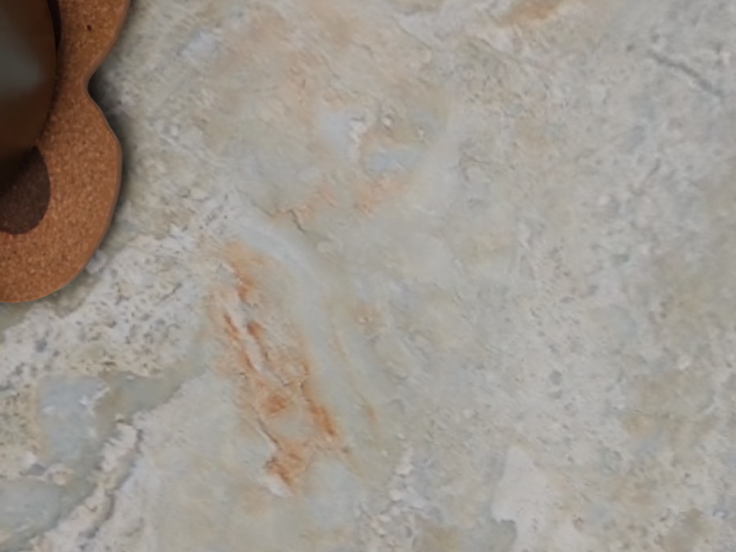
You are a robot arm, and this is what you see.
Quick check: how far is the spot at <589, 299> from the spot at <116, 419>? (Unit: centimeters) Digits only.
11.1

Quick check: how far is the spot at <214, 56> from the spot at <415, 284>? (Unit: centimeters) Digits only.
6.9

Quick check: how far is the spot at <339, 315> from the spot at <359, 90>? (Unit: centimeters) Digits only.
5.1

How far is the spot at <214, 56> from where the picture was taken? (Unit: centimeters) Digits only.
25.6

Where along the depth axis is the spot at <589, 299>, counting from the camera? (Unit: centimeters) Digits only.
26.3

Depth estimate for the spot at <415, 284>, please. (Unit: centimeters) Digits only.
26.1

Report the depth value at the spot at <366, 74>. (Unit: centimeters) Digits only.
25.8

